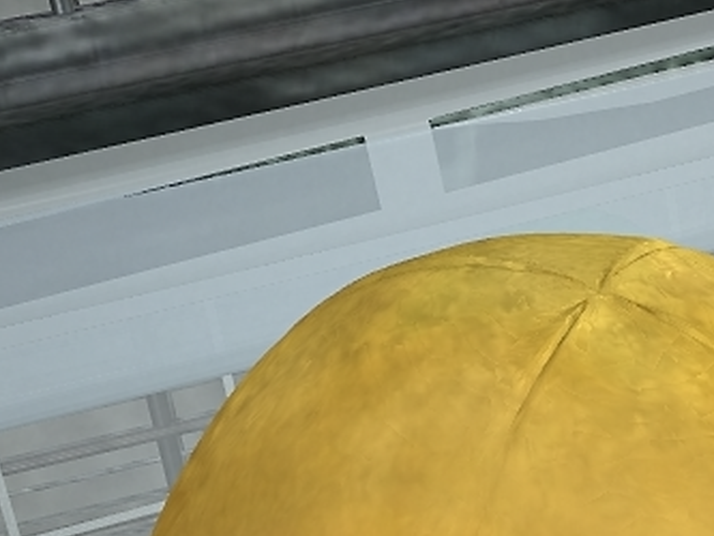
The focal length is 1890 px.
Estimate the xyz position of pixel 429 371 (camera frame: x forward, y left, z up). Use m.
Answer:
(0.127, -0.005, -0.007)

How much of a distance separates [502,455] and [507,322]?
11 millimetres

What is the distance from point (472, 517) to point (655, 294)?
23 millimetres

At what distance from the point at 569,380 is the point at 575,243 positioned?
0.058 ft

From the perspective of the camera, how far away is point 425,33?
20.7 centimetres

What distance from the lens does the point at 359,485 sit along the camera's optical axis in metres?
0.124

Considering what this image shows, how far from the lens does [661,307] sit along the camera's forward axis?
5.13 inches

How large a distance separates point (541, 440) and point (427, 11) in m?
0.091

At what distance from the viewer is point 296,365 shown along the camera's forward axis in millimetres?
137

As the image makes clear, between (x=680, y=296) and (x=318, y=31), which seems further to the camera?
(x=318, y=31)

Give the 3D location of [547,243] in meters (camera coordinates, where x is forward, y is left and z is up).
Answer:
(0.138, -0.014, 0.002)

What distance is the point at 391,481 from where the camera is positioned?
0.402ft

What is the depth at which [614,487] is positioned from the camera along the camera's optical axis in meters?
0.119

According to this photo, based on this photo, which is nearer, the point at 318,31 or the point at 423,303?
the point at 423,303

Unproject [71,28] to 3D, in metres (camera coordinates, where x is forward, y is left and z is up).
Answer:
(0.199, 0.029, 0.024)

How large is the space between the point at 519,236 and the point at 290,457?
0.026m

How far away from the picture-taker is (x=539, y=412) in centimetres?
12.1

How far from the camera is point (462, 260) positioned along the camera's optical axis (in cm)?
13.6

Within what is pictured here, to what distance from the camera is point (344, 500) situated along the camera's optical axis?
0.407 ft
